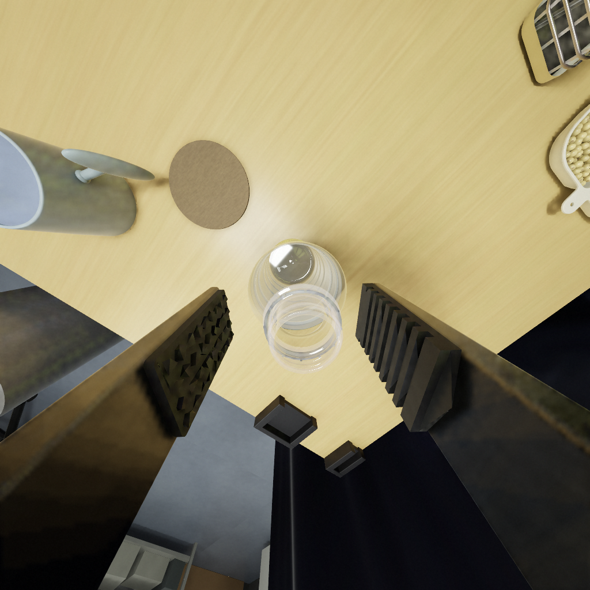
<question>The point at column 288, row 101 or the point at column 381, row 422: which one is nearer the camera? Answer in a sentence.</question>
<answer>In this photo, of the point at column 288, row 101 and the point at column 381, row 422, the one closer to the camera is the point at column 288, row 101.</answer>
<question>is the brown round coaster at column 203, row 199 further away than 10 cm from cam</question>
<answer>yes</answer>
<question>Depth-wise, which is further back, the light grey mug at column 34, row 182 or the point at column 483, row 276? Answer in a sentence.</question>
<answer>Given the light grey mug at column 34, row 182 and the point at column 483, row 276, the farther one from the lens is the point at column 483, row 276.</answer>
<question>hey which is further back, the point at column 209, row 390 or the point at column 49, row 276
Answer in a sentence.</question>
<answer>Between the point at column 209, row 390 and the point at column 49, row 276, the greater distance from the camera belongs to the point at column 209, row 390.</answer>
